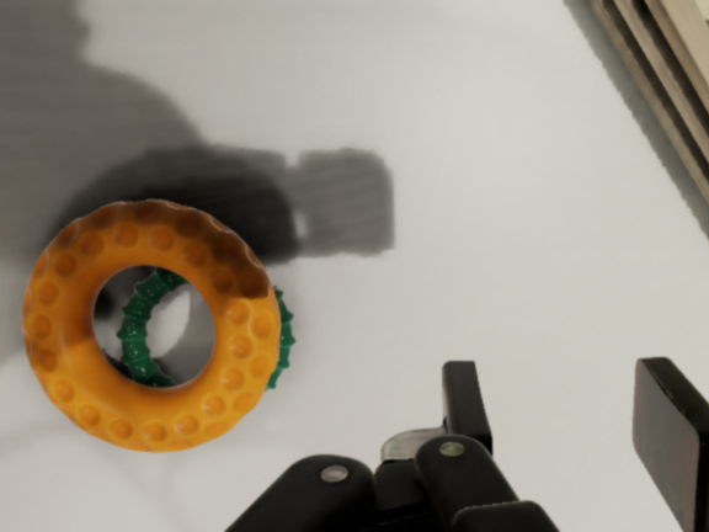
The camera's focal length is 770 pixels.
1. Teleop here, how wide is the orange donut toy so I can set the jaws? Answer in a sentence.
From the image, the width of the orange donut toy is estimated at 85 millimeters.
